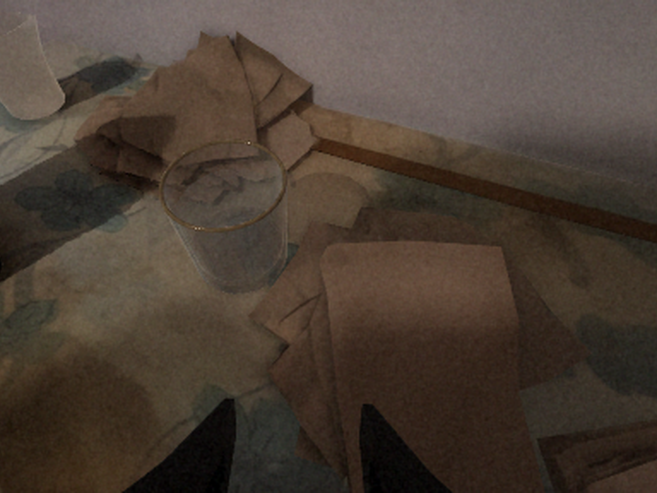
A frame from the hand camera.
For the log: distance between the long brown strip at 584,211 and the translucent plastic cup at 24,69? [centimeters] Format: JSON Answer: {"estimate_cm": 61.3}
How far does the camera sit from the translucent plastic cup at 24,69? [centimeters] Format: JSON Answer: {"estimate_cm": 35.8}
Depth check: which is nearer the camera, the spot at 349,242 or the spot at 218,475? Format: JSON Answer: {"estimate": "spot at 218,475"}
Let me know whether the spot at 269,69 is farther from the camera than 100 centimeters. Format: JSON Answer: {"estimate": false}
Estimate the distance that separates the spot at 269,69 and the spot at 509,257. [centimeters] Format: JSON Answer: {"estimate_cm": 33.7}
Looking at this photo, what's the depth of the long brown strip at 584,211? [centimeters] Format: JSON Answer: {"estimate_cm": 36.0}
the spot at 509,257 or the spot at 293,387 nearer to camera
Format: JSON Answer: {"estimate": "spot at 293,387"}
